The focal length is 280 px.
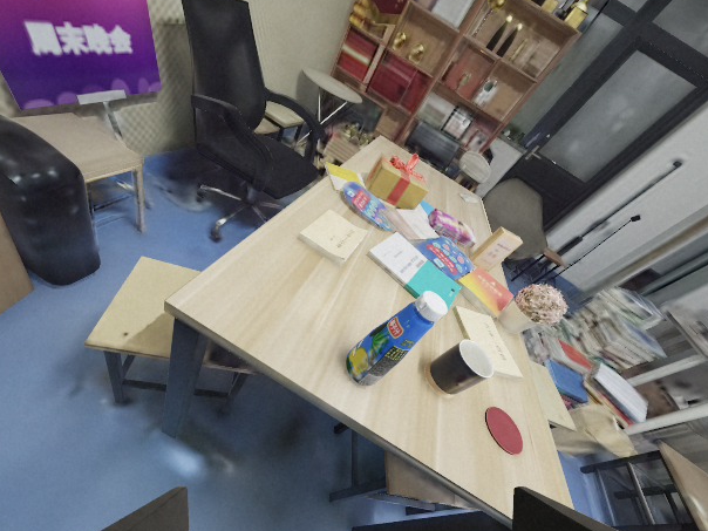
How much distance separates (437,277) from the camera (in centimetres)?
88.8

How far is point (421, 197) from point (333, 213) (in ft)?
1.430

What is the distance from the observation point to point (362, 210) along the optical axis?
95.4 cm

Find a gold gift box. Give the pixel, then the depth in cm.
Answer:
(393, 190), 110.0 cm

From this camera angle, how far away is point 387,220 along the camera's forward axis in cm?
99.8

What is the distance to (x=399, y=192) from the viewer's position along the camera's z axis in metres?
1.106

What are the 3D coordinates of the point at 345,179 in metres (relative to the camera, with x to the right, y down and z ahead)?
(-0.038, -0.329, 1.084)

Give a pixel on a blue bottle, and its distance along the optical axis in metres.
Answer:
(407, 334), 0.414 metres

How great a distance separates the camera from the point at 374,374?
18.30 inches

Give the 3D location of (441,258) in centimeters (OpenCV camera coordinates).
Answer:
(29.0, -2.3, 96.3)

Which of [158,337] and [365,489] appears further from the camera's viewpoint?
[365,489]

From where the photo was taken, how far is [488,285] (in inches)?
39.30

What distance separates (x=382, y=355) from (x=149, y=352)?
0.573m

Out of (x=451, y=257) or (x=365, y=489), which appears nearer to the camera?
(x=365, y=489)

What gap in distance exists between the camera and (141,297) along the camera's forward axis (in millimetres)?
694

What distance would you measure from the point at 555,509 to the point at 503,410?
0.693 metres

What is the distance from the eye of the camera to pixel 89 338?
572 mm

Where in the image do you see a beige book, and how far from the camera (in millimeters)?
(320, 236), 728 millimeters

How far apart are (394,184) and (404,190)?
48mm
